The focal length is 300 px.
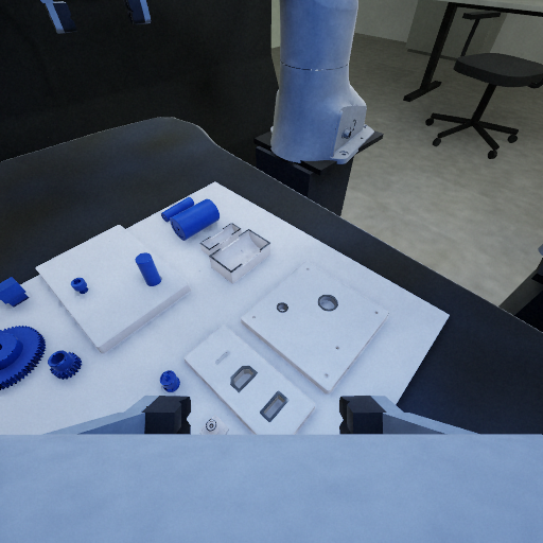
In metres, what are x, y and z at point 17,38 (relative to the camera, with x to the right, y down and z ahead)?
(-0.732, -0.671, 0.855)

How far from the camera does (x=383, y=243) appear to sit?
0.403 metres

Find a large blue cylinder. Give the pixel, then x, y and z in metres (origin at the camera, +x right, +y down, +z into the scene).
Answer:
(185,227), at (-0.108, -0.055, 0.372)

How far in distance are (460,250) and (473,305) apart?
1.327 m

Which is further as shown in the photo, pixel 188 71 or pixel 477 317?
pixel 188 71

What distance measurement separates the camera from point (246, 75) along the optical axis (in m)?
1.415

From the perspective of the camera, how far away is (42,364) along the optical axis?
28.0 centimetres

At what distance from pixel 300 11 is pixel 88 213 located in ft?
1.343

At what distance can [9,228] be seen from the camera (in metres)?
0.418

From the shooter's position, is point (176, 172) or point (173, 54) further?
point (173, 54)

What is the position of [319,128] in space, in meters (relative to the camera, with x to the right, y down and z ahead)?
(0.081, -0.239, 0.498)

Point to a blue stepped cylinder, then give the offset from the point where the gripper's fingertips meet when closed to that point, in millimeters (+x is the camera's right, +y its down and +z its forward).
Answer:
(167,379), offset (-87, 43, 153)

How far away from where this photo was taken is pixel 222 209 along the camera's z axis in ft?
1.439

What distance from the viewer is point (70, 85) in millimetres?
995

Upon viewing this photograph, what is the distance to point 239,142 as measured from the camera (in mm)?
1467

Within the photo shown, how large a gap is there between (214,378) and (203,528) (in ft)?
0.806

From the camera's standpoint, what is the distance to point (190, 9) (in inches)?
43.80

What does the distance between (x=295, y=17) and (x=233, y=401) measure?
48.7 centimetres

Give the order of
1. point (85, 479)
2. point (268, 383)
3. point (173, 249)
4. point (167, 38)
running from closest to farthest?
point (85, 479) → point (268, 383) → point (173, 249) → point (167, 38)
